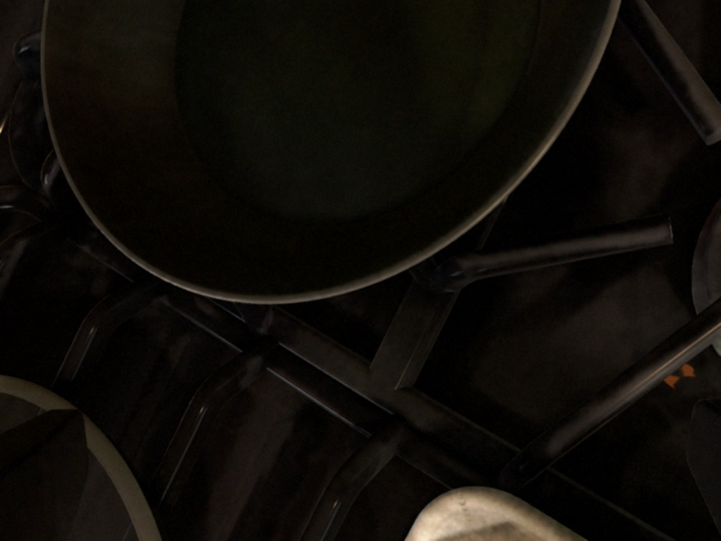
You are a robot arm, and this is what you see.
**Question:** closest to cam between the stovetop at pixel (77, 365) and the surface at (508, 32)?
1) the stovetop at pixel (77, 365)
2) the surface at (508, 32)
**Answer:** 2

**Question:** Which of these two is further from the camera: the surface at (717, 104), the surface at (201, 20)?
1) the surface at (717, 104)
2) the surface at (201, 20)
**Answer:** 2

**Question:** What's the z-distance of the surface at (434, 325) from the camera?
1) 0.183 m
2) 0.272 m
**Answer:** 2

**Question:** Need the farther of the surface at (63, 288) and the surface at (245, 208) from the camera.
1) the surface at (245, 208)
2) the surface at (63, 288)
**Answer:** 2

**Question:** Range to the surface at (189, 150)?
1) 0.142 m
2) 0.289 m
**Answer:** 2

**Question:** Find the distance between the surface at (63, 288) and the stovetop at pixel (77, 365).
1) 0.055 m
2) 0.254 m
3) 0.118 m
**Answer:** 3

